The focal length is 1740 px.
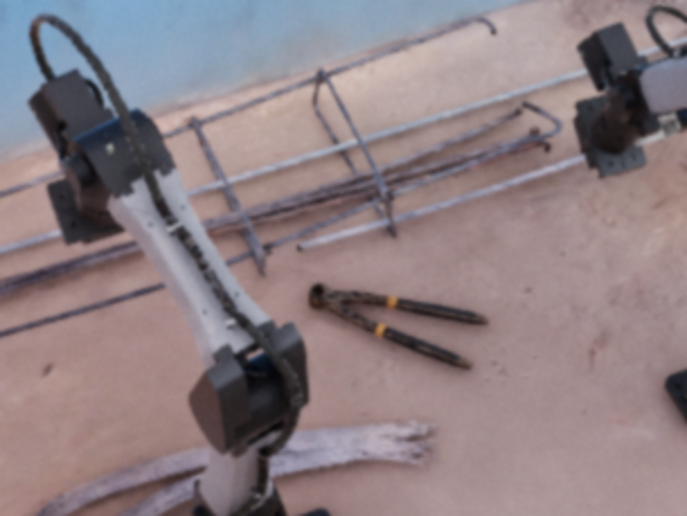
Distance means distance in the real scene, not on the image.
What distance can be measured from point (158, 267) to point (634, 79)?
67.9 centimetres

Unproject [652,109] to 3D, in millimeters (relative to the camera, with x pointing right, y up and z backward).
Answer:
(348, 167, -1949)

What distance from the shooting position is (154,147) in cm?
153.8

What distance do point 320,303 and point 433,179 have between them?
20.6cm

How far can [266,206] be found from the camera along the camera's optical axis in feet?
7.180

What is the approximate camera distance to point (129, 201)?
151.9 centimetres

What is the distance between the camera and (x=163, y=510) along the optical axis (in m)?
1.917

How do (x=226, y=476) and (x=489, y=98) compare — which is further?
(x=489, y=98)

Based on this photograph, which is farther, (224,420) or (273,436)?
(273,436)

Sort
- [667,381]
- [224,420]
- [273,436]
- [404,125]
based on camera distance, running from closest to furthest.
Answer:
[224,420] < [273,436] < [667,381] < [404,125]

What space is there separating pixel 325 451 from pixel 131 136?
2.008 feet

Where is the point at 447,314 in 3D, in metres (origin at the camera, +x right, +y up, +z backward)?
(0.125, -0.068, -2.100)

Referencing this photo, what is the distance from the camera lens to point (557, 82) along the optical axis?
2.325m

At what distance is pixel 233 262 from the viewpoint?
2.086 m

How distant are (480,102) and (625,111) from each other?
354 millimetres

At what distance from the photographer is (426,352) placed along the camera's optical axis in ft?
6.779

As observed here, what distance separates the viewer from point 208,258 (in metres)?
1.521
